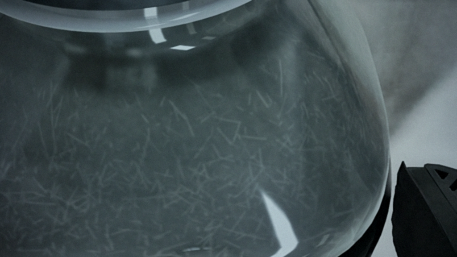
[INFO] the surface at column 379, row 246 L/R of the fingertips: right
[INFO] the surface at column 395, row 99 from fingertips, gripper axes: 5 cm to the right, 2 cm up, 1 cm forward
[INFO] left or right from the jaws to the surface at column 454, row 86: right
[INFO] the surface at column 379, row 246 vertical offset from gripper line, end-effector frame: 4 cm down
